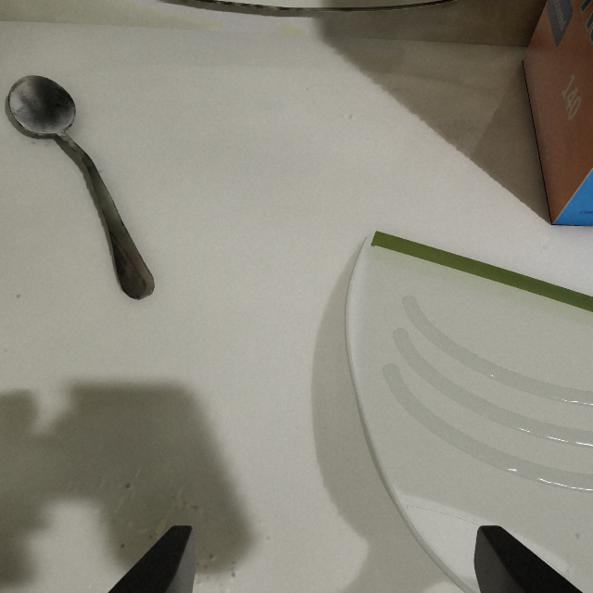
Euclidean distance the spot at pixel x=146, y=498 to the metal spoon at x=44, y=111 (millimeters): 261
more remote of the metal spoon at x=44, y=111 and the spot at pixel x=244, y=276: metal spoon at x=44, y=111
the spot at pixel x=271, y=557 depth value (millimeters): 227
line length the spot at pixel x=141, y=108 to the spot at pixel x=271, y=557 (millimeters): 291
